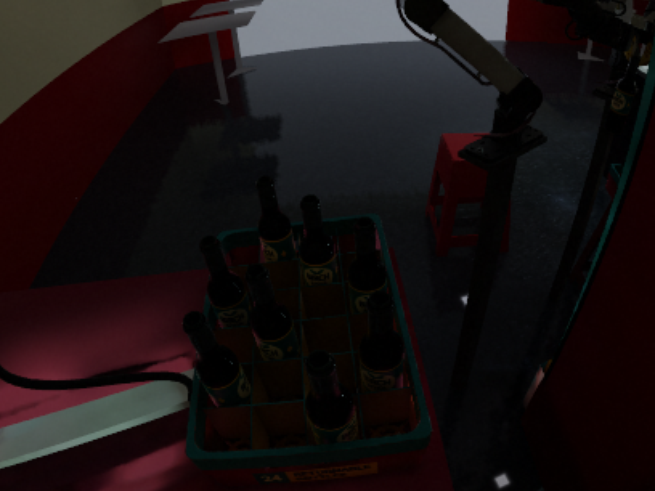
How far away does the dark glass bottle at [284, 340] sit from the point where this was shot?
approx. 52.6 centimeters

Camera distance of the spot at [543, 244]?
approx. 192.2 centimeters

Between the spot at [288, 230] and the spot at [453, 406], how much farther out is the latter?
approx. 70.4 centimeters

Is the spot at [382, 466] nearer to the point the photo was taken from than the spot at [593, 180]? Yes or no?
yes

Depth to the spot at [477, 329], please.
approx. 118.6 centimeters

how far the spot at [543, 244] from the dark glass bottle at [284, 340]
approx. 177.3 centimeters

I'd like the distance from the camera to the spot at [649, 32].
approx. 74.6 centimeters

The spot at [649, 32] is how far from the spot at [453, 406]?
approx. 127.2 centimeters

